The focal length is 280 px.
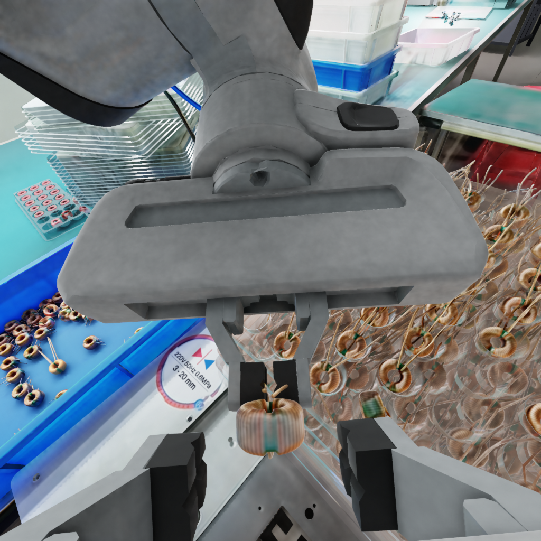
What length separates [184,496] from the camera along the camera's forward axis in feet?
0.204

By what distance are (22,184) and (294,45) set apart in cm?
101.0

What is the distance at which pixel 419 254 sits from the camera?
0.122 metres

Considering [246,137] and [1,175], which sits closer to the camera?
[246,137]

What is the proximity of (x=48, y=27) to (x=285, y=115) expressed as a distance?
0.414ft

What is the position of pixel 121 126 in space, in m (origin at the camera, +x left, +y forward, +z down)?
(0.275, 0.514, -0.266)

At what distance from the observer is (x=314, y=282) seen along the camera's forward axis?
0.122 meters

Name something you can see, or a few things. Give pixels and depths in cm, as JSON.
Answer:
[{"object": "untrimmed coil", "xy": [255, 437], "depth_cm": 7.9}]

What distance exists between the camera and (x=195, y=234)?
0.138 metres

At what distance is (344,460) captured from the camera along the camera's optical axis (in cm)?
7.6

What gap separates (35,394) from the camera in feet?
1.283

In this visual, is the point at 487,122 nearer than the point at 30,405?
No

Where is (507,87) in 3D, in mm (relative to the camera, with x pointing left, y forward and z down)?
(-862, 1011, -663)

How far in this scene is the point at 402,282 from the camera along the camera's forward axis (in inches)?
4.76

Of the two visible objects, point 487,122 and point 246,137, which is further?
point 487,122

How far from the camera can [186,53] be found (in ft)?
0.514

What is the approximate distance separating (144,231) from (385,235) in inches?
4.64

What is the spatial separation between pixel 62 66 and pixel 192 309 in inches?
5.93
